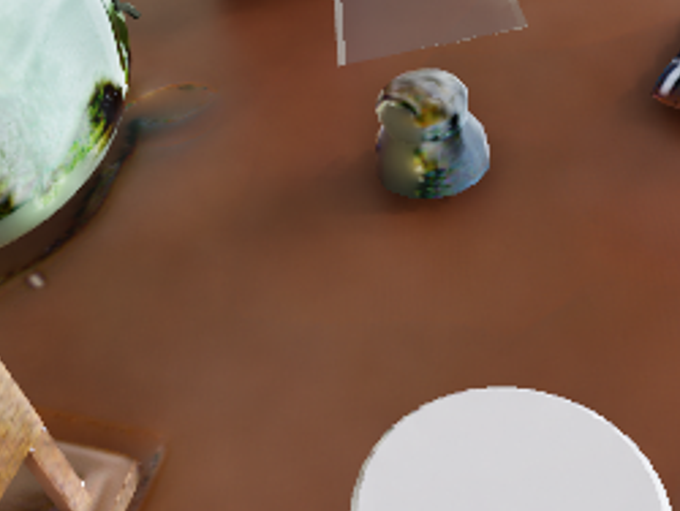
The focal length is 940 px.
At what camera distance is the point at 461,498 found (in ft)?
0.357

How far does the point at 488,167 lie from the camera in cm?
25.1

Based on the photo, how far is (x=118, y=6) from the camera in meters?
0.269

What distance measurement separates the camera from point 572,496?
10.7 centimetres

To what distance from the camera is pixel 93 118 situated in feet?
0.802

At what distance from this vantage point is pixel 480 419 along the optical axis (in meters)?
0.116

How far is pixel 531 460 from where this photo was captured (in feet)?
0.364

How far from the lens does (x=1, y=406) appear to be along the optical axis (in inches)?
6.18

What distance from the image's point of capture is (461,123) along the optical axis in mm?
241
